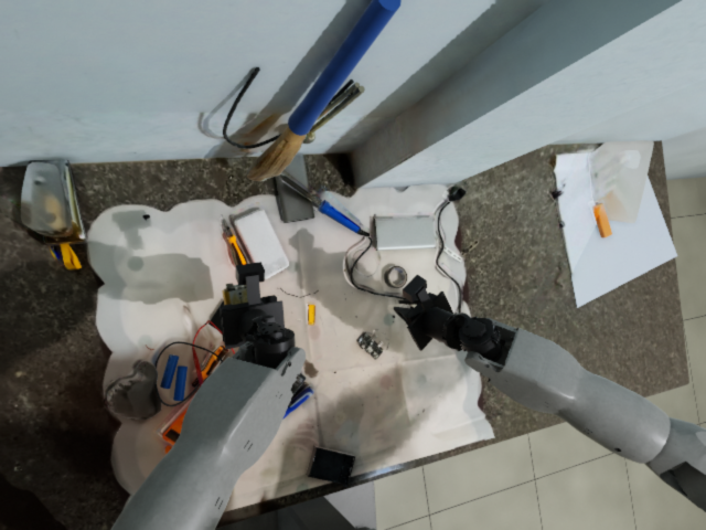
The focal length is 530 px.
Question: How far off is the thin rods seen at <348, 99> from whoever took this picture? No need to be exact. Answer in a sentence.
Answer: Its depth is about 0.8 meters.

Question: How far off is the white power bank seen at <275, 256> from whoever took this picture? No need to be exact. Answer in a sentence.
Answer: Its depth is about 1.1 meters.

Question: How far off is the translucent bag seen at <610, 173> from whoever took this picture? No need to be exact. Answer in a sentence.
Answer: Its depth is about 1.5 meters.

